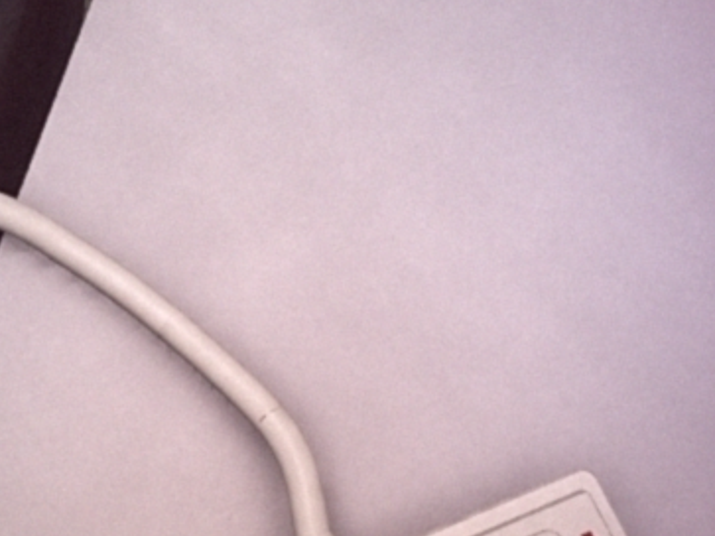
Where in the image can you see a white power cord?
(34, 229)

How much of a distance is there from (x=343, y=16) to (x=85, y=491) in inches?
6.33

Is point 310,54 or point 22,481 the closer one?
point 22,481

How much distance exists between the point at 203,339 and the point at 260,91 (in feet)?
0.271

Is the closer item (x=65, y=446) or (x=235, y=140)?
(x=65, y=446)

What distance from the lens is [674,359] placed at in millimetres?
540

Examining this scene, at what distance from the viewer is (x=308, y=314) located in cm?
52.5

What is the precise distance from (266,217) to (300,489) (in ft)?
0.277

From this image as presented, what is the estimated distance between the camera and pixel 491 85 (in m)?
0.564

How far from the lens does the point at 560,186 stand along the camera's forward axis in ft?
1.821

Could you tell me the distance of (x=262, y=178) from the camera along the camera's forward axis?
1.767ft

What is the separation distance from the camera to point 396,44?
1.849ft

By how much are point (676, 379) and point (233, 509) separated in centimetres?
12.8

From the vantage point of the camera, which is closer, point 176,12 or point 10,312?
point 10,312

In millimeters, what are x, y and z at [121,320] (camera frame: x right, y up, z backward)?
(-62, -14, -514)

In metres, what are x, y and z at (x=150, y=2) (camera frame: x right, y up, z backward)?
(-0.059, 0.075, -0.554)

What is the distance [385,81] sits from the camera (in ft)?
1.831

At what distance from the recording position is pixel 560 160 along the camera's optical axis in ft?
1.832
